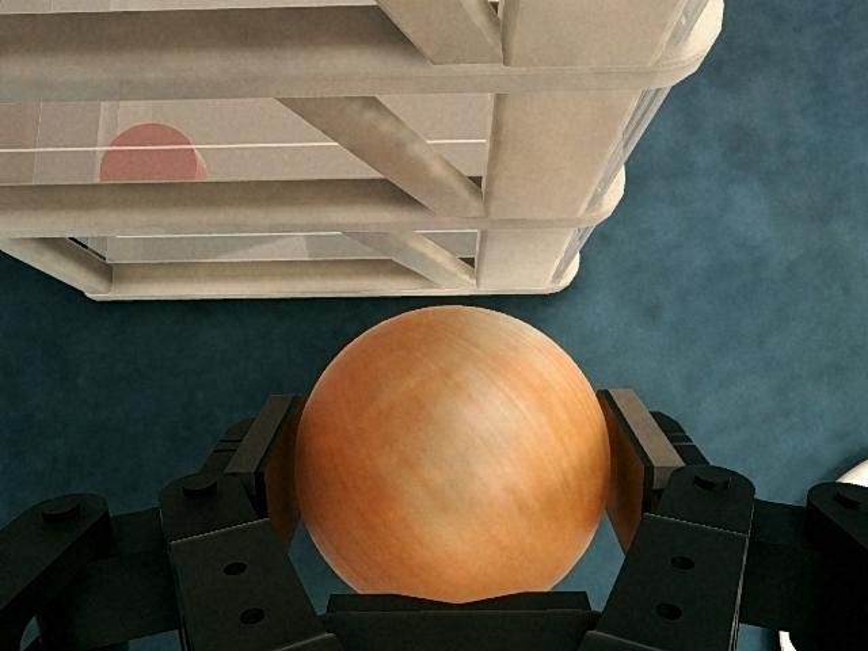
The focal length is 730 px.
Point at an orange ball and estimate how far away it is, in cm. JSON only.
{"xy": [450, 465], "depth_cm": 11.7}
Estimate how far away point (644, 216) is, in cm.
23.5
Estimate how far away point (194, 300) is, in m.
0.234
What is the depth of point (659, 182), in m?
0.238
